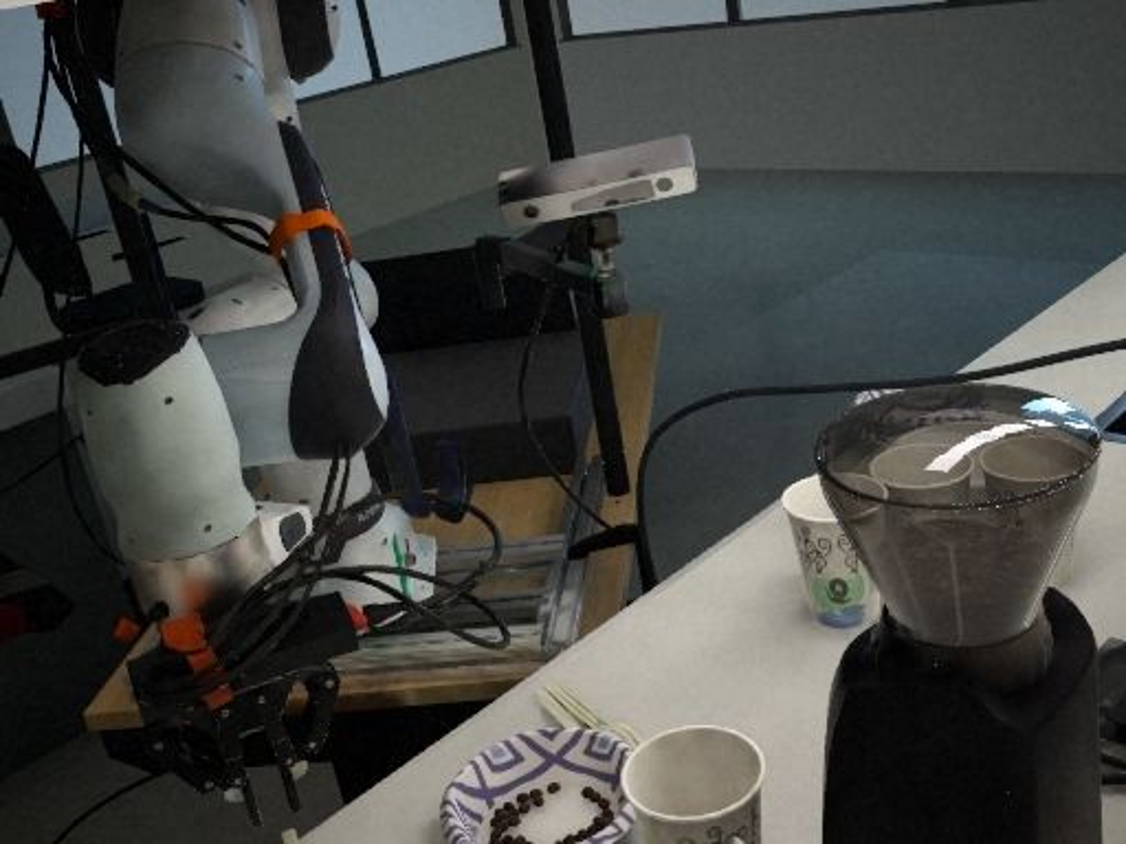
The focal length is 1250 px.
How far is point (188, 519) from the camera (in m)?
0.763
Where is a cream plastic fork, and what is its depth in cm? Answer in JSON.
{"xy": [557, 693], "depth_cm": 105.7}
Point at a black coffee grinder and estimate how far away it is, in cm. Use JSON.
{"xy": [1025, 726], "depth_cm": 60.3}
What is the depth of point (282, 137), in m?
0.897
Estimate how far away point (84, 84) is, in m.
1.507
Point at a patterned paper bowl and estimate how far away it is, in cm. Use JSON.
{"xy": [533, 748], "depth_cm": 95.2}
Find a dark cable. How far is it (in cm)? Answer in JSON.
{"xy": [957, 379], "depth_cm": 108.8}
